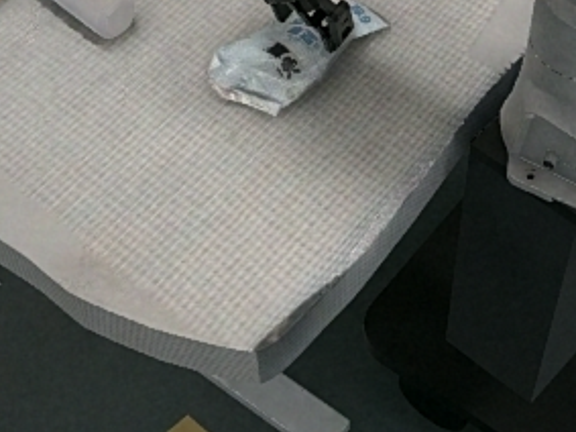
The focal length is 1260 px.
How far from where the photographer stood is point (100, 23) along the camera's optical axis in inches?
54.22

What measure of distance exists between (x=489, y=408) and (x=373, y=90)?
1.980 ft

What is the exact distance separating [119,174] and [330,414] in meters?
0.72

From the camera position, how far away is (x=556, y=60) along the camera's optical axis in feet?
3.78

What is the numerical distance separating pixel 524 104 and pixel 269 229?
28.0 centimetres

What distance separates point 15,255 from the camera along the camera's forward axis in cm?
127.9

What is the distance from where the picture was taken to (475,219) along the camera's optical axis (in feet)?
4.64

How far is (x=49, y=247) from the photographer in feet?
4.13

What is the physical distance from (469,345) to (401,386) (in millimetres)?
281

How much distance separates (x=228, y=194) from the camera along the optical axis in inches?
50.61

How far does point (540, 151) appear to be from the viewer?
124.5 centimetres

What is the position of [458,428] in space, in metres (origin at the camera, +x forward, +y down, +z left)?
(1.865, 0.315, -0.253)

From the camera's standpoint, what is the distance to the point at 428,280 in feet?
6.17

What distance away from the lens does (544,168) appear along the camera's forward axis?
1.26 m

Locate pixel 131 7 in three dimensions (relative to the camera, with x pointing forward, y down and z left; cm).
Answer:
(139.3, -23.1, 17.3)

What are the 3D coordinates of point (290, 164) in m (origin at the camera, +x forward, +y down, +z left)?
(1.304, -0.054, -0.002)

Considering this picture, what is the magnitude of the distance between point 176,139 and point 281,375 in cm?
69.8

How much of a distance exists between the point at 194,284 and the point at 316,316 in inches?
4.87

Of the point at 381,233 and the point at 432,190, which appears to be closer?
the point at 381,233
